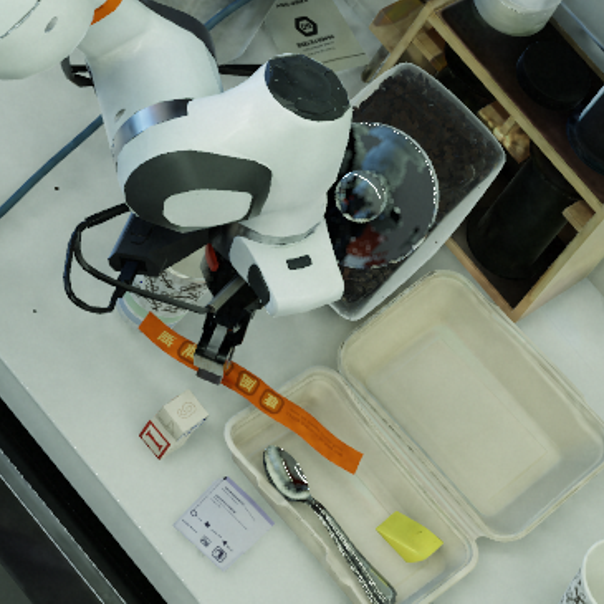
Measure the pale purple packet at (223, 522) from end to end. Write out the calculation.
Actual size ≈ 6.2 cm
Opposite edges: (197, 498), (250, 547)
Size in the image = √((250 - 197)² + (547 - 498)²) = 72 px
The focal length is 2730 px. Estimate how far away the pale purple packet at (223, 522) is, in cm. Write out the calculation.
Distance from the camera = focal length · actual size / size in the image = 2730 · 6.2 / 72 = 235.1 cm
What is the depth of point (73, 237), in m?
2.11
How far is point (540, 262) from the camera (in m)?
2.64
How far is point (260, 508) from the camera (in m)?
2.37
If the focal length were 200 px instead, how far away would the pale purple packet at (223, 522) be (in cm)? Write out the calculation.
Distance from the camera = focal length · actual size / size in the image = 200 · 6.2 / 72 = 17.2 cm
